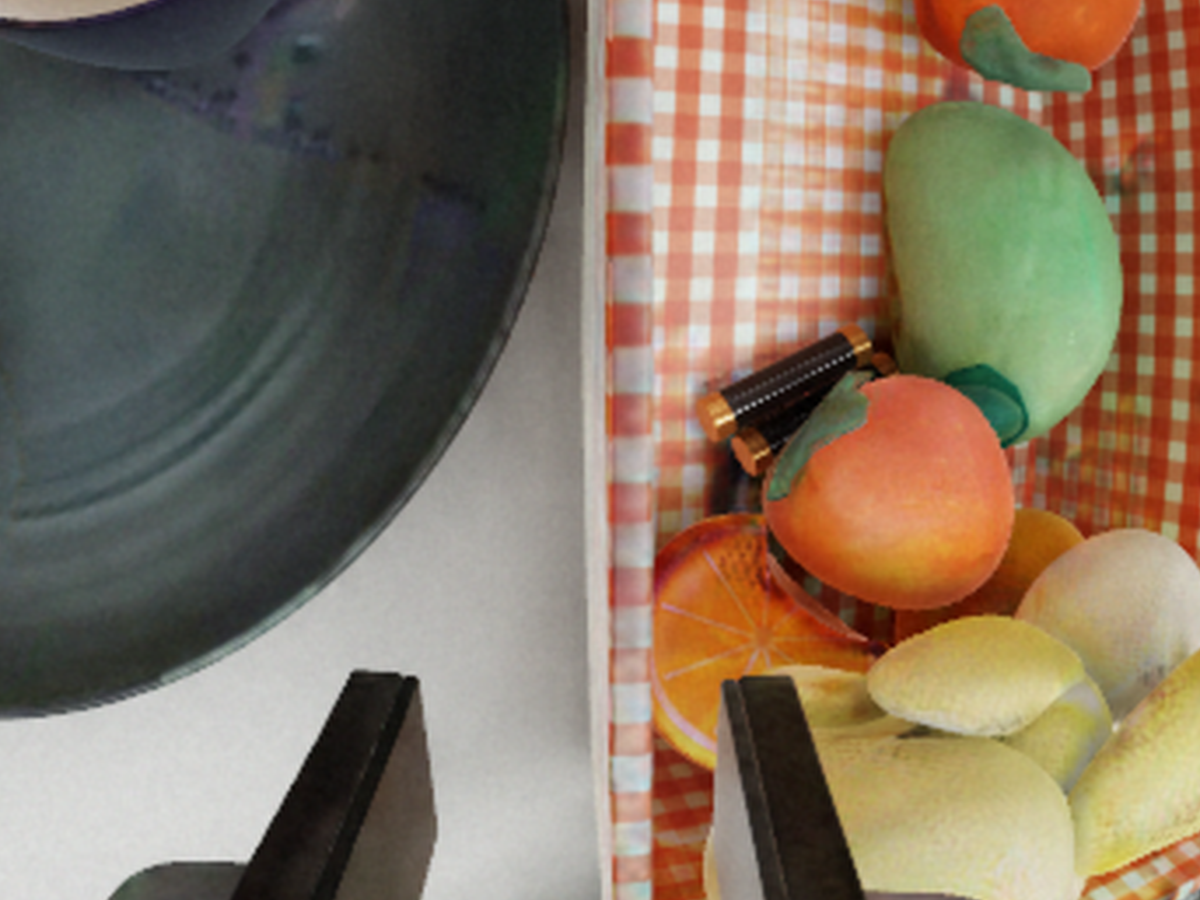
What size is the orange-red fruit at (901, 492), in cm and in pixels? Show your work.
Physical size ~ 4.8 cm
Edge pixels: (817, 577), (981, 413)
Size in the image = sqrt((981 - 817)**2 + (577 - 413)**2) = 232 px
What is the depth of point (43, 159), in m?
0.164
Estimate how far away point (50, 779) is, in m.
0.176
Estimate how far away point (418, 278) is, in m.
0.183
